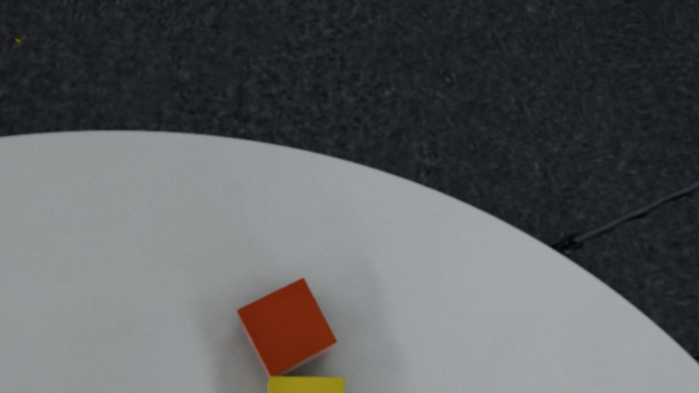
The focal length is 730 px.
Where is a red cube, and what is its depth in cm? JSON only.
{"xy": [281, 323], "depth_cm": 48.1}
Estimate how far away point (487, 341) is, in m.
0.56
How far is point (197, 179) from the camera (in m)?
0.54
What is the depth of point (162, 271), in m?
0.52
